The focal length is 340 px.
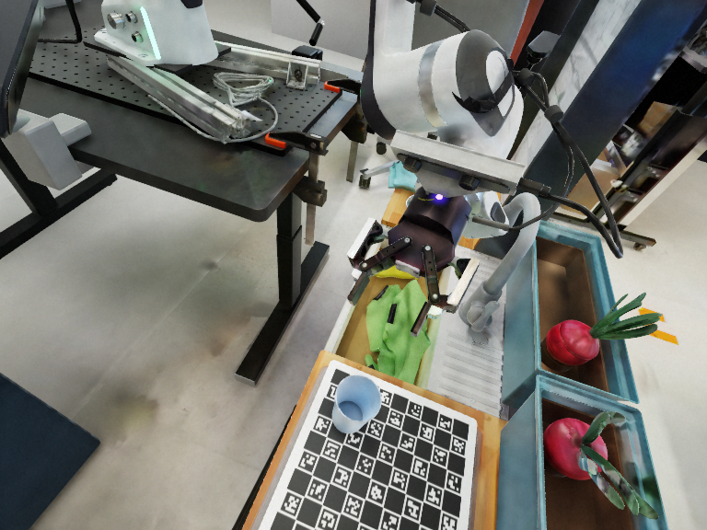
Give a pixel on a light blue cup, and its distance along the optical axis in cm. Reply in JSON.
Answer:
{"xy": [359, 401], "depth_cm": 40.7}

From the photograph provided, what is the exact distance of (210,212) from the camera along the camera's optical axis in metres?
1.476

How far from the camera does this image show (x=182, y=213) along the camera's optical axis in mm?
1448

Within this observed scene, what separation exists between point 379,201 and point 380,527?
4.847 feet

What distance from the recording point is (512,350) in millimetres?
457

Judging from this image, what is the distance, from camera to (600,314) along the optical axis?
425 mm

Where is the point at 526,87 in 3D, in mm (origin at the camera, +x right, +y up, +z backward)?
(197, 203, -391)

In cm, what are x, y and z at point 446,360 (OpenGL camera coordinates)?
(14.3, -14.6, -52.5)

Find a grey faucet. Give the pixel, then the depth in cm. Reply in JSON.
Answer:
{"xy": [508, 260], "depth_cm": 47.6}

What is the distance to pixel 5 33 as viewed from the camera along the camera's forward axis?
0.636 feet

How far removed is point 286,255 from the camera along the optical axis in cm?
96.3

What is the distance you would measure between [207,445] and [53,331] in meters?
0.609

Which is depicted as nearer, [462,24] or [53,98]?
[462,24]

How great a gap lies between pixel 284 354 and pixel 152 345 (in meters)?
0.405

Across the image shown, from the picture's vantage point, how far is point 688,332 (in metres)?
1.413

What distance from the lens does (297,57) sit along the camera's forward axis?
749 millimetres

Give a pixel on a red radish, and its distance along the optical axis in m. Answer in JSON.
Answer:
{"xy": [573, 342], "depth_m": 0.381}

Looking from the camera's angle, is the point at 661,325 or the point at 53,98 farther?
the point at 661,325

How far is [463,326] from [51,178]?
67.8 centimetres

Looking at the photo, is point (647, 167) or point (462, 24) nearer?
point (462, 24)
